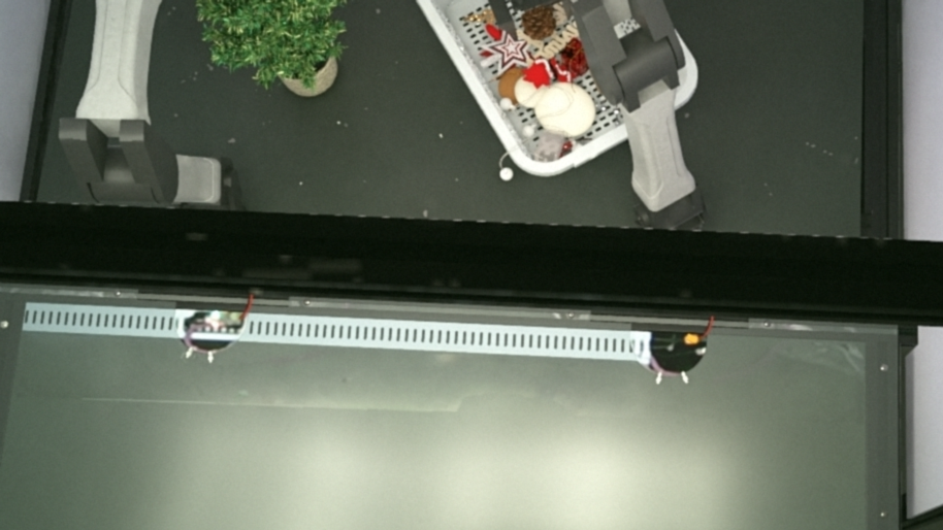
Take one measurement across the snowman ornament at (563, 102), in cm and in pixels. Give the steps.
Physical size: about 13.5 cm
Opposite edges: (514, 68), (592, 123)
Size in the image = sqrt((592 - 514)^2 + (123 - 68)^2) = 95 px
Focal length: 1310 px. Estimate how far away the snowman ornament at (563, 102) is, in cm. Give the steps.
Depth = focal length * physical size / size in the image = 1310 * 13.5 / 95 = 186.2 cm
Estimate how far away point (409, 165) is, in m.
1.806
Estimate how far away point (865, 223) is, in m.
1.777
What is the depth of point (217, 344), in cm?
175.7
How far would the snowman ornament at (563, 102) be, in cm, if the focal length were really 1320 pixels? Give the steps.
Depth = focal length * physical size / size in the image = 1320 * 13.5 / 95 = 187.6 cm
